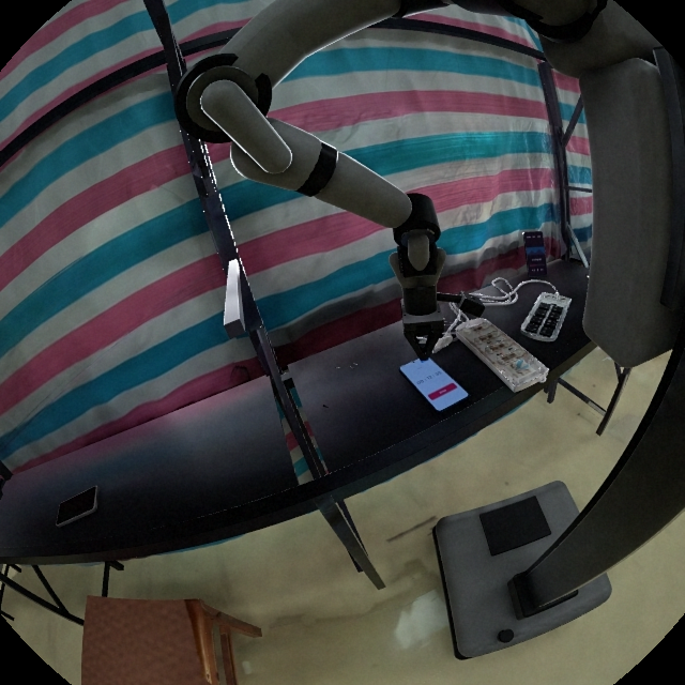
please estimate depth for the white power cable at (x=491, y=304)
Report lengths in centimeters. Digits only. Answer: 75.9
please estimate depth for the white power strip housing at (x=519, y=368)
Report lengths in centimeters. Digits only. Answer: 52.3
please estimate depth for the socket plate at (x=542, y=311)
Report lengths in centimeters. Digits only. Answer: 66.7
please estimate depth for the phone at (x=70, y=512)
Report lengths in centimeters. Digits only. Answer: 41.4
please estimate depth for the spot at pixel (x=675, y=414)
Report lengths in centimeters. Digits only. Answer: 14.7
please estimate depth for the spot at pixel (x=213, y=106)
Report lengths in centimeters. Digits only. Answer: 16.9
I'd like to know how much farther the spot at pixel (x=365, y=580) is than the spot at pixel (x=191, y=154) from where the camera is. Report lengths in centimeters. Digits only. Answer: 35.1
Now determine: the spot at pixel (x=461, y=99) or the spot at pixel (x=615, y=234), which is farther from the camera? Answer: spot at pixel (x=461, y=99)
